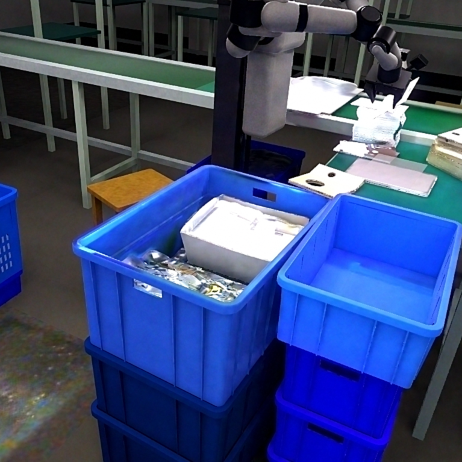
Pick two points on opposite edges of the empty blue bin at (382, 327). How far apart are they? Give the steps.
Real span ≈ 33.2 cm
Edges: (282, 266), (447, 308)
Span in pixels = sqrt((447 - 282)^2 + (308 - 266)^2) = 170 px
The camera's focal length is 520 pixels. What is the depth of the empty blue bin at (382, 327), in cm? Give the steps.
Depth = focal length * real span / span in pixels = 520 * 33.2 / 170 = 101.6 cm
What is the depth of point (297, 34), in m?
1.612
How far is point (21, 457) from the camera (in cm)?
156.6
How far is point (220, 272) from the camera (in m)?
1.451
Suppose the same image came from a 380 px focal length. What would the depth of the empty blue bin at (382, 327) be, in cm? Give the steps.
Depth = focal length * real span / span in pixels = 380 * 33.2 / 170 = 74.2 cm
